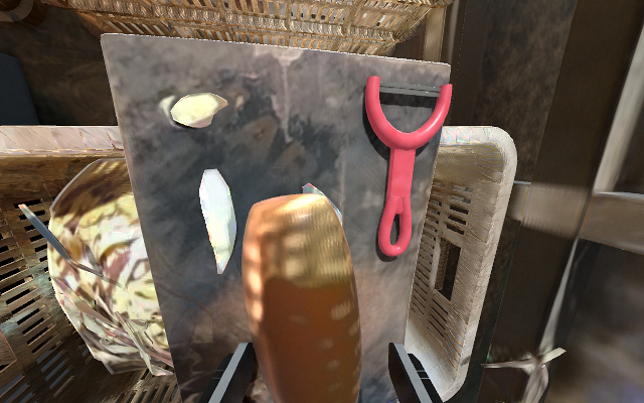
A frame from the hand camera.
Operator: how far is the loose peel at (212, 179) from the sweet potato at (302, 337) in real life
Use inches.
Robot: 4.2 in
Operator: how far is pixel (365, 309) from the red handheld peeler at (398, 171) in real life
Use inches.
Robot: 5.2 in
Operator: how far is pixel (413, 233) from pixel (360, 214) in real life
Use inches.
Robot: 2.2 in
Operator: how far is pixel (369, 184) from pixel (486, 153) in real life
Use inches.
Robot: 5.7 in
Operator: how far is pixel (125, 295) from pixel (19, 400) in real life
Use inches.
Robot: 6.2 in
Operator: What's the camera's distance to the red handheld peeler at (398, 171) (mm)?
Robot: 147 mm
